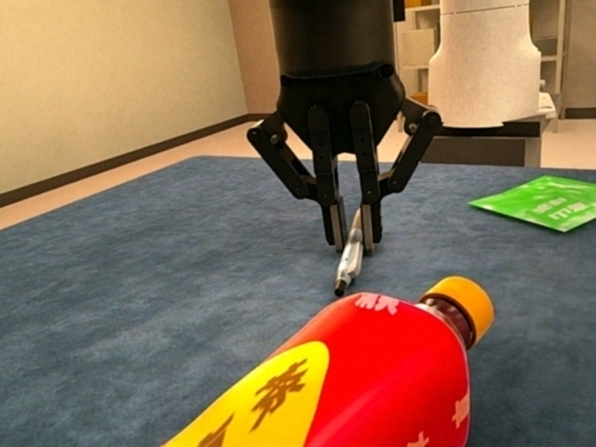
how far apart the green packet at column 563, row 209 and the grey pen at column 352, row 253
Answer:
17.2 centimetres
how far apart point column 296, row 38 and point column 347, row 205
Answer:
20.2 centimetres
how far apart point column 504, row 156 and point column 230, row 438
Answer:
57.7 centimetres
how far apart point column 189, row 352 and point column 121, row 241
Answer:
20.6 centimetres
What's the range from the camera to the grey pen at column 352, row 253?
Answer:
33.7 centimetres
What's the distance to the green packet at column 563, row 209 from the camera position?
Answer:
36.5 centimetres
